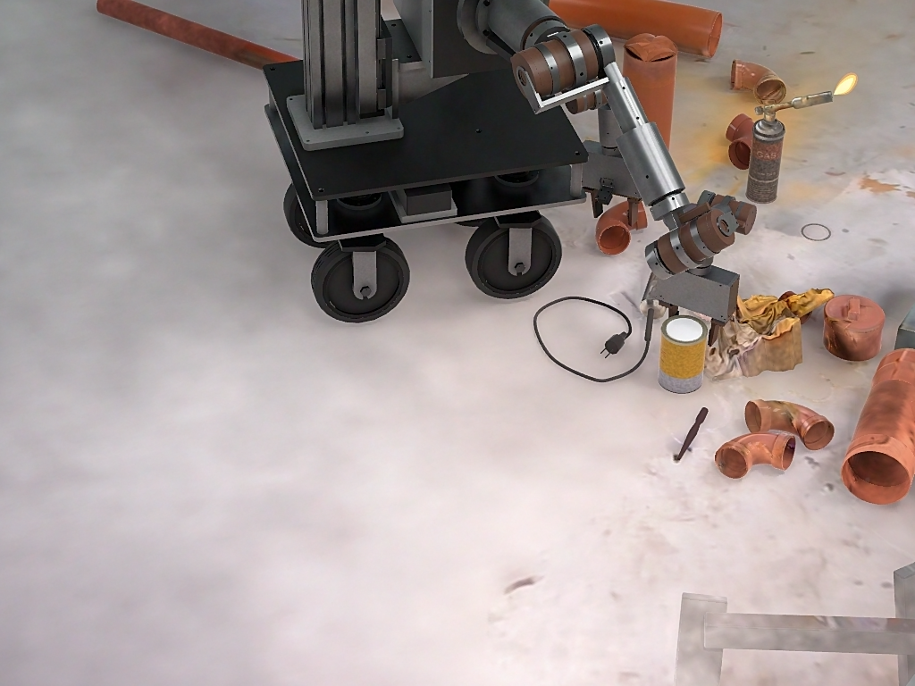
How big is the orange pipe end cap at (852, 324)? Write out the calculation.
Physical size ≈ 13.3 cm
Edges: (847, 360), (857, 295)
Size in pixels = √((857 − 847)² + (360 − 295)²) = 66 px
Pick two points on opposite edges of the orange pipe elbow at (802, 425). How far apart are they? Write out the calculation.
Physical size ≈ 16.7 cm
Edges: (745, 409), (833, 435)
Size in pixels = √((833 − 745)² + (435 − 409)²) = 92 px
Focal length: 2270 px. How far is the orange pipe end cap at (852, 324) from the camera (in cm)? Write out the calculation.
Distance from the camera = focal length × physical size / size in pixels = 2270 × 13.3 / 66 = 457.4 cm
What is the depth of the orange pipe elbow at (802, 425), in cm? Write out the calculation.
Distance from the camera = focal length × physical size / size in pixels = 2270 × 16.7 / 92 = 412.1 cm
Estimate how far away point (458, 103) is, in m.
4.310
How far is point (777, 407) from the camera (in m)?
4.123
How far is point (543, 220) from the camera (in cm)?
436.1
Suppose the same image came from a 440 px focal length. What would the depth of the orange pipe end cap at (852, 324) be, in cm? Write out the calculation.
Distance from the camera = focal length × physical size / size in pixels = 440 × 13.3 / 66 = 88.7 cm
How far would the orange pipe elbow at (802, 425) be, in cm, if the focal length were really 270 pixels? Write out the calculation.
Distance from the camera = focal length × physical size / size in pixels = 270 × 16.7 / 92 = 49.0 cm
